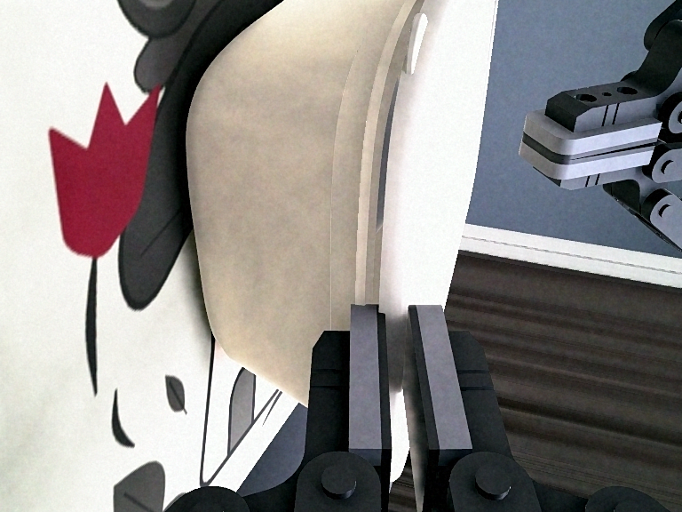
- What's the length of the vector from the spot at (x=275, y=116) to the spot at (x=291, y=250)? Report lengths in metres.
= 0.028
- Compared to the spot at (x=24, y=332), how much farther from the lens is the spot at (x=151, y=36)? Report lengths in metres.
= 0.020
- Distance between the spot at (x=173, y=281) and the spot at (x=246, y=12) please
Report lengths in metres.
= 0.069
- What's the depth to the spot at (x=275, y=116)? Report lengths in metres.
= 0.132
